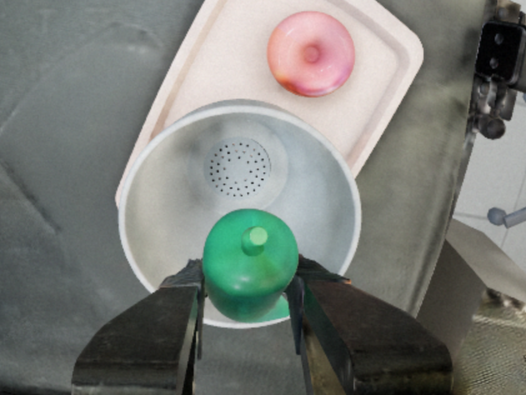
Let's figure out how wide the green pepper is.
about 27 millimeters
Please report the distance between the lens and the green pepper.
about 113 millimeters
